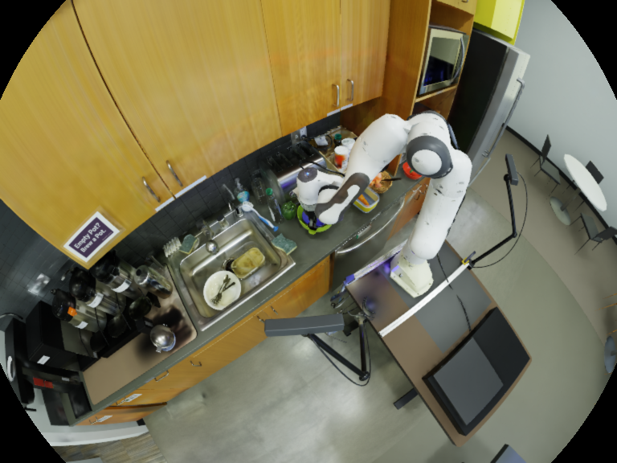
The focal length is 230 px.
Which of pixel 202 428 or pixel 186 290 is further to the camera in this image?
pixel 202 428

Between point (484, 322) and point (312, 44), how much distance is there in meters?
1.28

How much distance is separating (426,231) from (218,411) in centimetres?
190.6

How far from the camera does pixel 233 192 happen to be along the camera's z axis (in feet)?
4.12

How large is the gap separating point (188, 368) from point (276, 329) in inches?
40.68

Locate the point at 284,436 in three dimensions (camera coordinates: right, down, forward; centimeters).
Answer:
(-17.5, 152.0, 122.8)

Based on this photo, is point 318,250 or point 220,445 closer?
point 318,250

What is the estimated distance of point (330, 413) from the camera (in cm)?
132.0

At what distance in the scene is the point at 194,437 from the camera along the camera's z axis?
3.880 feet

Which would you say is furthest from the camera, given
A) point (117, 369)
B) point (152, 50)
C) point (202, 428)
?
point (202, 428)

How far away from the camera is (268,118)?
0.73m

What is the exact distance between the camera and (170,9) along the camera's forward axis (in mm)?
290

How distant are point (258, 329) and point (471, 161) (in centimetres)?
186.1

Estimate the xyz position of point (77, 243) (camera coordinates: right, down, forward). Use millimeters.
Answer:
(-763, 38, 489)

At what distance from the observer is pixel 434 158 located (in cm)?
42.0

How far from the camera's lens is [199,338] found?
0.89 meters

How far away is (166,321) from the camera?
36.47 inches

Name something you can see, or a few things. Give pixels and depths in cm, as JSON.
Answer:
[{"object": "flat rectangular box", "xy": [458, 375], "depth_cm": 63.4}, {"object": "dishwasher door", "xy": [358, 246], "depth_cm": 118.1}, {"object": "cabinet door", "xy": [313, 63], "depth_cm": 66.1}, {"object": "silver metal pitcher", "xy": [160, 288], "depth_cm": 84.7}]
